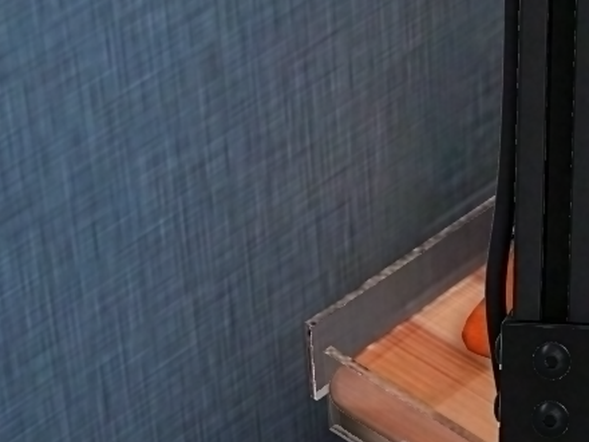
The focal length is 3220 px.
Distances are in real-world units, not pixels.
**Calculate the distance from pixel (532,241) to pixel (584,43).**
Best guess: 4.8 centimetres.

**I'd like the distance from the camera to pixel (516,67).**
The depth is 75.5 centimetres.

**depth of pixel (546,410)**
About 75.3 centimetres from the camera.

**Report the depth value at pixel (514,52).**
Roughly 75.4 centimetres from the viewpoint.

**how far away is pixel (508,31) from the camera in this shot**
Maybe 75.4 centimetres.

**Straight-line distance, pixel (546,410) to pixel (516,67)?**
I get 8.1 centimetres.

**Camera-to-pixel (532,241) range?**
About 75.2 centimetres.

